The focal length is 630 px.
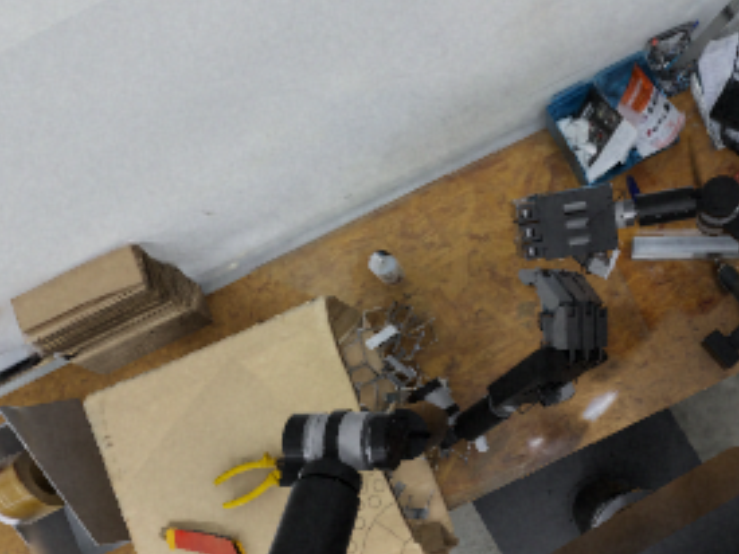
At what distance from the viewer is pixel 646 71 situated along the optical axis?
4.102 ft

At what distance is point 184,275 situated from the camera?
1349 millimetres

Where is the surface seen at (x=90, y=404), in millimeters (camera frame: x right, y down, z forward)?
(-445, 226, 1136)

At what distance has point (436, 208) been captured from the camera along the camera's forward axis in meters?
1.350

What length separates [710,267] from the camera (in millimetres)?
1160

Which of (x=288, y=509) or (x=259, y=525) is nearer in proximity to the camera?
(x=288, y=509)

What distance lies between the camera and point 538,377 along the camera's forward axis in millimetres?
795

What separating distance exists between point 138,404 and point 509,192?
2.598 ft

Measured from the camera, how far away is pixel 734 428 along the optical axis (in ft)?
5.702

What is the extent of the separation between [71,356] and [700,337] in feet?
3.923

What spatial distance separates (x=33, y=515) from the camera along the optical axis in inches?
48.68

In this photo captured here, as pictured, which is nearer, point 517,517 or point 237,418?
point 237,418

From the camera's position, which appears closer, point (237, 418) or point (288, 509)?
point (288, 509)

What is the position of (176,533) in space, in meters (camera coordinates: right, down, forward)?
(-0.294, 0.405, 0.998)

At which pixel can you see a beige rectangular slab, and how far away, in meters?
(197, 442), 1.040 meters

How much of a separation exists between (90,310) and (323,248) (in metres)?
0.438

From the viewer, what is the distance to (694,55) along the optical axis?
1190 millimetres

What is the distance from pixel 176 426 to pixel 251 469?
15.1 centimetres

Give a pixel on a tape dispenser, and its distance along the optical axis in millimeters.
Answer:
[68,531], 1350 millimeters
